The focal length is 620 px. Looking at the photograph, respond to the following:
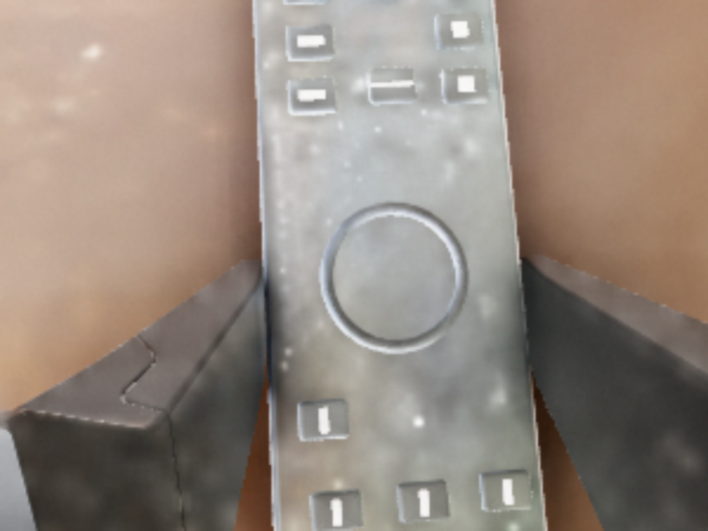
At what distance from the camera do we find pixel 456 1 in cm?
10.2

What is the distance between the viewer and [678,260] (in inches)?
5.10

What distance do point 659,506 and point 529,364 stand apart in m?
0.032

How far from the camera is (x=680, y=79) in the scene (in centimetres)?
13.1

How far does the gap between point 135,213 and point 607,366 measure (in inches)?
3.46

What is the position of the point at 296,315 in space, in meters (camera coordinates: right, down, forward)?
(-0.010, 0.007, 0.098)

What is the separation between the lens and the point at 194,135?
122mm

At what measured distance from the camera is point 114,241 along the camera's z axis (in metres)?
0.120

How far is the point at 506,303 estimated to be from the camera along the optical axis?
0.102 meters

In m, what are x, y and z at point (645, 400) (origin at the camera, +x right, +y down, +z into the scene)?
(0.033, 0.015, 0.075)

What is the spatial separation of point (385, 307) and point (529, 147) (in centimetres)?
5.2

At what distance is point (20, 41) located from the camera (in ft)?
0.390

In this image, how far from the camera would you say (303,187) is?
0.099 metres
